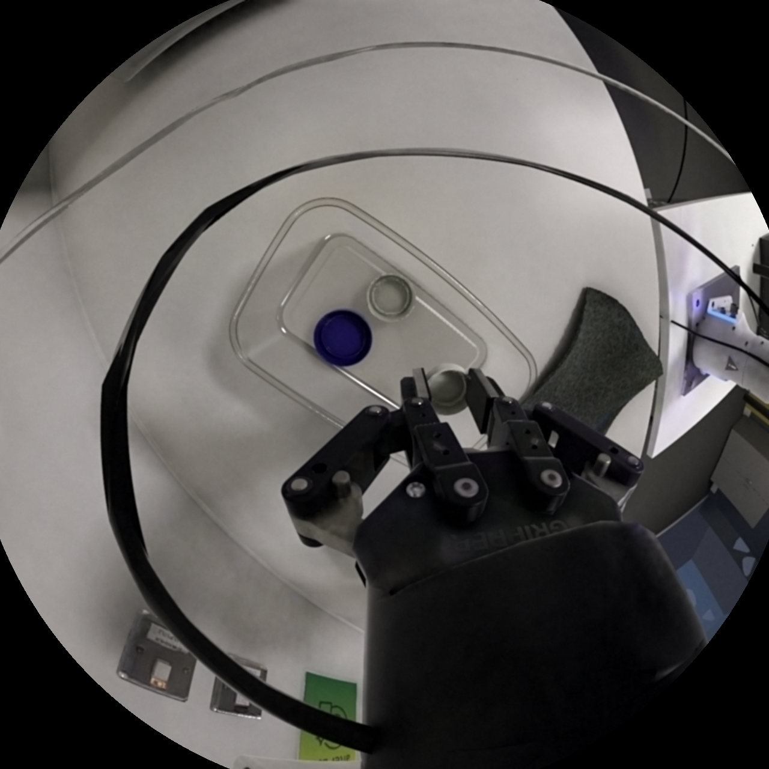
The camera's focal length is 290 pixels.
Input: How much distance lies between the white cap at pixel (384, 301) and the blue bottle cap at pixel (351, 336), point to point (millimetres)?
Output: Close to 35 millimetres.
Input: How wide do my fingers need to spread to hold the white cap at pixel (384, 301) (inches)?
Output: That'd be about 1.3 inches.
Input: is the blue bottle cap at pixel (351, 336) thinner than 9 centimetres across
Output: Yes
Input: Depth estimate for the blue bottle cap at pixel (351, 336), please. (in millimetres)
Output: That's 203 millimetres.
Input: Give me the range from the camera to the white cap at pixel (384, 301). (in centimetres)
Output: It's roughly 19.2 centimetres from the lens.
